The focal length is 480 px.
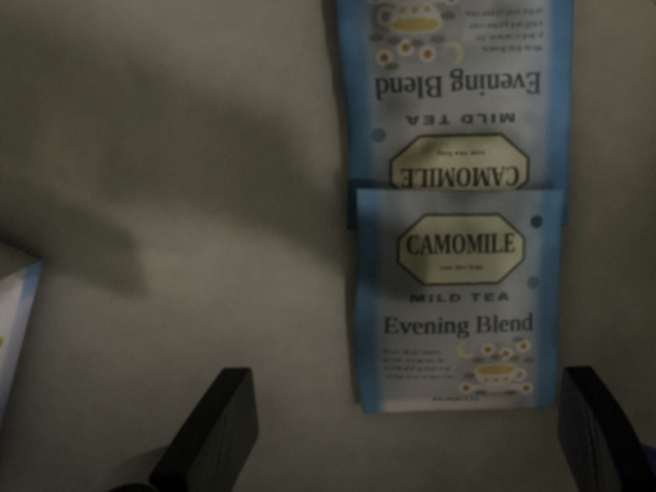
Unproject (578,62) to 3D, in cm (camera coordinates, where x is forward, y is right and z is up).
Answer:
(12.7, 7.3, 5.4)

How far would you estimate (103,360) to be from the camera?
0.602 ft

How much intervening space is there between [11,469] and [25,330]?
0.194 ft

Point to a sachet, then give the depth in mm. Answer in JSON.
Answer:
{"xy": [496, 283], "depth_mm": 147}

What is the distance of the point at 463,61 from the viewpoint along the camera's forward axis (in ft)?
0.423

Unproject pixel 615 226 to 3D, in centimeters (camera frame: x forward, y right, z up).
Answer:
(14.0, 9.3, 0.6)

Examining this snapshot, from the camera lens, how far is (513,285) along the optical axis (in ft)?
0.483

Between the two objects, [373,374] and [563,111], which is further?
[373,374]

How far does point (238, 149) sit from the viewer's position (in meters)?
0.152

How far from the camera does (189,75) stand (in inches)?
5.81

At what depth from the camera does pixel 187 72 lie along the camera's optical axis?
0.147 m

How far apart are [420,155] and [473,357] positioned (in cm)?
7.1

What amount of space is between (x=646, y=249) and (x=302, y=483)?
0.494ft

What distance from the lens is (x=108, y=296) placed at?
0.575 feet

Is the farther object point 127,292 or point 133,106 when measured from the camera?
point 127,292

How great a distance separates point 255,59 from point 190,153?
3.5 centimetres

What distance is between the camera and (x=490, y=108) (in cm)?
13.2

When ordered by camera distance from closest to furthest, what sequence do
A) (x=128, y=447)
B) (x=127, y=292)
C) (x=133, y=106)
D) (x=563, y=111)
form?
1. (x=563, y=111)
2. (x=133, y=106)
3. (x=127, y=292)
4. (x=128, y=447)
